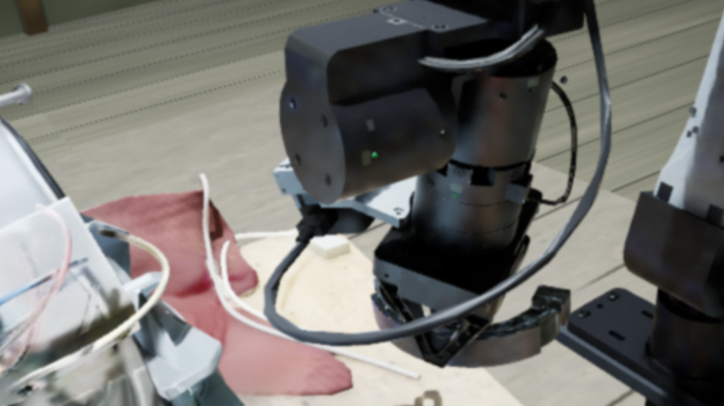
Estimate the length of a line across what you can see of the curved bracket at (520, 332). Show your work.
Actual span ≈ 7.4 cm
Edge pixels: (477, 367), (570, 295)
Span in pixels = √((570 - 477)² + (367 - 295)²) = 118 px
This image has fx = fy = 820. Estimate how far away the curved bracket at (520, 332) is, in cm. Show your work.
Distance = focal length · actual span / span in pixels = 820 · 7.4 / 118 = 51.4 cm
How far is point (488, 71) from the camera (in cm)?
35.9
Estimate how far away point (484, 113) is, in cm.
37.2
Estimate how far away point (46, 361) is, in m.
0.23
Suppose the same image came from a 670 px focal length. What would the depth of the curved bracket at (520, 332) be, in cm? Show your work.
Distance = focal length · actual span / span in pixels = 670 · 7.4 / 118 = 42.0 cm
